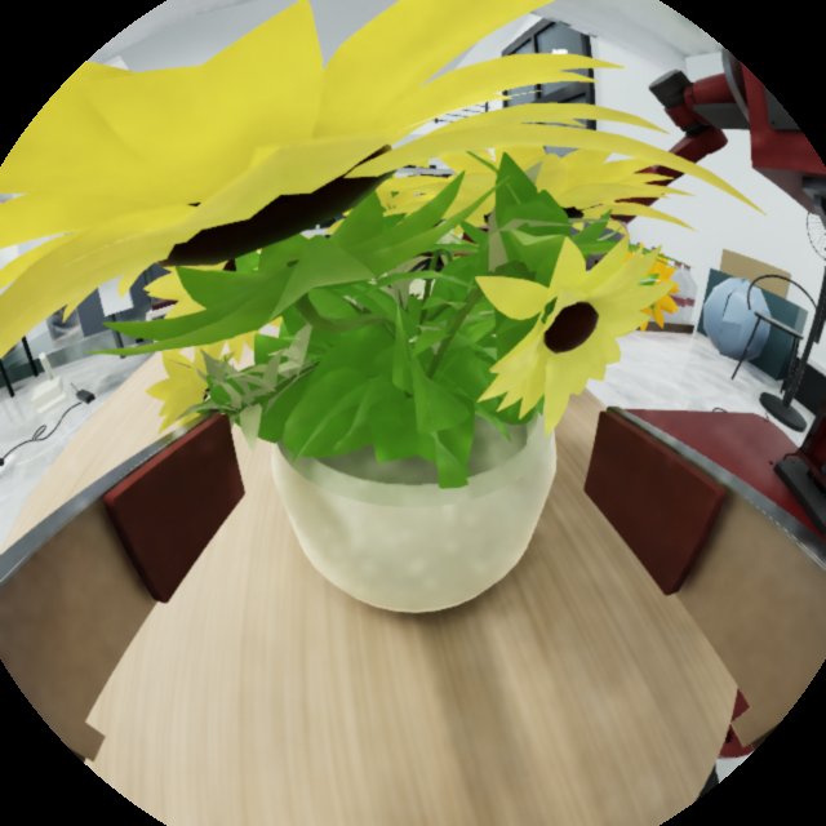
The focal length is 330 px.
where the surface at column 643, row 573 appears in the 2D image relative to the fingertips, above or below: below
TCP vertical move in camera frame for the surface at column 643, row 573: down
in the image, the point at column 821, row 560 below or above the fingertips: below
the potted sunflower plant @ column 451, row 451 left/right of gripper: right
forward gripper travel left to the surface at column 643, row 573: 2 cm
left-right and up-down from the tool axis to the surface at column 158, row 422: left 23 cm, then down 5 cm
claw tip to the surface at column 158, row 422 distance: 28 cm
